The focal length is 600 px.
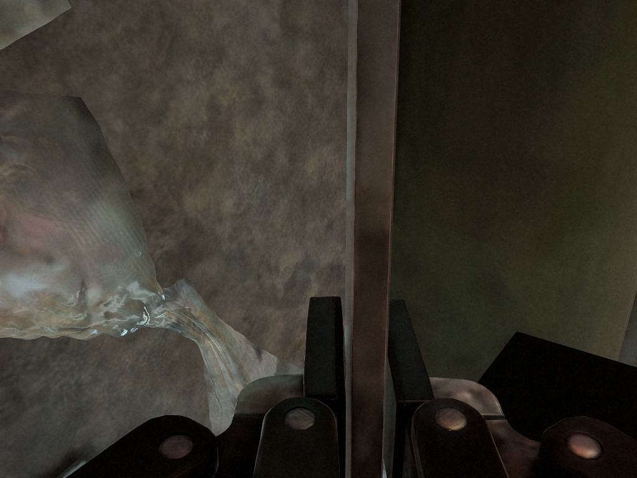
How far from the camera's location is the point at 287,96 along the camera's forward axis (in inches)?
12.60

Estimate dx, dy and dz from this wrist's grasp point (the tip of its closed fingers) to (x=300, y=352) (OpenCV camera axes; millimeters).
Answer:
(-21, 50, 246)

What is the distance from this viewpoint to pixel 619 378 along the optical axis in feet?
1.068

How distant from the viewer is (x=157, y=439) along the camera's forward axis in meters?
0.089

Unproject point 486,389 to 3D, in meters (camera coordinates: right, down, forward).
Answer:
(0.030, 0.027, 0.108)

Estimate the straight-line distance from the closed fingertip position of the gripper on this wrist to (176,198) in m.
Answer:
0.166

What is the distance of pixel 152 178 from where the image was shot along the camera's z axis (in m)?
0.268

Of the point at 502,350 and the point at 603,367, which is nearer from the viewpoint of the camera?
the point at 603,367

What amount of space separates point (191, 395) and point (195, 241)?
85 millimetres

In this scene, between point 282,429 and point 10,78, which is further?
point 10,78

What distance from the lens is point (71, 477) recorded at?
82 millimetres

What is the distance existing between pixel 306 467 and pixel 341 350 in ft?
0.110

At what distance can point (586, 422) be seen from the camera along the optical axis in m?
0.092

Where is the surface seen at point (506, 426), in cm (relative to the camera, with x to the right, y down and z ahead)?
(3.1, 3.1, 10.0)

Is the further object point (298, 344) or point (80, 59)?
point (298, 344)

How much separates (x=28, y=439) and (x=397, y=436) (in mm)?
207

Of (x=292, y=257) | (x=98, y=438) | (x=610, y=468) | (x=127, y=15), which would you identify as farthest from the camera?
(x=292, y=257)

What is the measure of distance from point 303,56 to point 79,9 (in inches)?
4.98

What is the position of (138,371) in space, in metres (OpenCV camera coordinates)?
(-0.086, 0.063, 0.288)

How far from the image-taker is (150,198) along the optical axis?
0.883 ft

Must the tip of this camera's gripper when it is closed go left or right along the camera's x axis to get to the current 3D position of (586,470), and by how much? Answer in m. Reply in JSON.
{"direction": "right", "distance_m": 0.028}

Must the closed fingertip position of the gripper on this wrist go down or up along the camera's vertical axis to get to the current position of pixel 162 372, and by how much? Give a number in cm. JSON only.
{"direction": "down", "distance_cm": 4.4}

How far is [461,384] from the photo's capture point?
0.109m

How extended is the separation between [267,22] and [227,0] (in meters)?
0.027

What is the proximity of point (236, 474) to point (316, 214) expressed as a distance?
0.278 meters

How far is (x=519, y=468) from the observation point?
91mm

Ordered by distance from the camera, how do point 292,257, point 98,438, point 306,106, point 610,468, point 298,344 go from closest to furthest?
point 610,468 → point 98,438 → point 306,106 → point 292,257 → point 298,344
